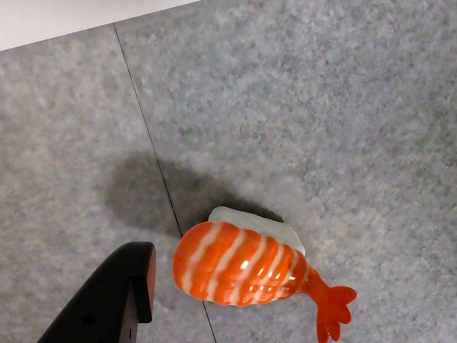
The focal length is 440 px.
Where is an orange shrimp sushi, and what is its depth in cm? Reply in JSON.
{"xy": [233, 242], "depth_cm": 10.5}
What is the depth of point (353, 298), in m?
0.104
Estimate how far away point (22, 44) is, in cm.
9.9
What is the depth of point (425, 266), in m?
0.145
